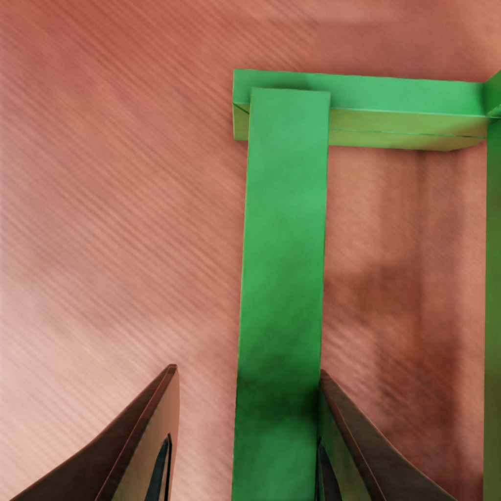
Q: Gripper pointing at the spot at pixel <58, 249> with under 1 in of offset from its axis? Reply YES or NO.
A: NO
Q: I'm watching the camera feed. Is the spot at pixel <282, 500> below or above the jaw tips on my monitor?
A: below
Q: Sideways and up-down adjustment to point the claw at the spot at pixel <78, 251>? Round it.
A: left: 2 in and up: 1 in
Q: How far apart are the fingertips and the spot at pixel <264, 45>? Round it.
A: 4 in
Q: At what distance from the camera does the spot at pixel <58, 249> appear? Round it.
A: 5 in
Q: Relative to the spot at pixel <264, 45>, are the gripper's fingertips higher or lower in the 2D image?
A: lower
